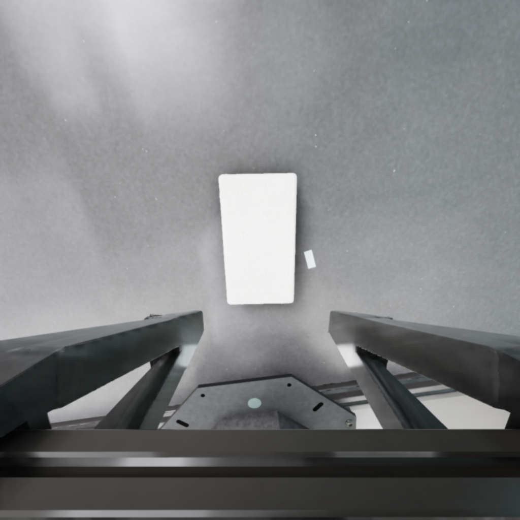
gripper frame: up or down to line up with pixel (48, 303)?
down
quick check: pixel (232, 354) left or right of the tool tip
left
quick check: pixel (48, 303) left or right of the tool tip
left
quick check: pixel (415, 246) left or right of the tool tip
right
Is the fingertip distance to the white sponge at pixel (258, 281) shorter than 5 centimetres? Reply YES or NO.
NO
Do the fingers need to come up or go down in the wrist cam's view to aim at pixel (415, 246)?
up
